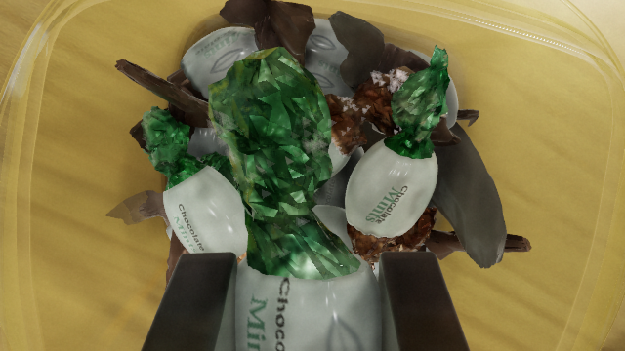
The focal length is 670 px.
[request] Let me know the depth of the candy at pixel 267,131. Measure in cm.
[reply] About 7.7cm.
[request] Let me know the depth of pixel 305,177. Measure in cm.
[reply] About 7.9cm.
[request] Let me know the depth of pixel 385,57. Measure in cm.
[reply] About 16.5cm.
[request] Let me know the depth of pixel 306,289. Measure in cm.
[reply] About 8.0cm.
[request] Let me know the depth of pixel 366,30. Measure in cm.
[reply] About 14.4cm.
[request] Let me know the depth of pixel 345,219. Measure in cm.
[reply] About 16.8cm.
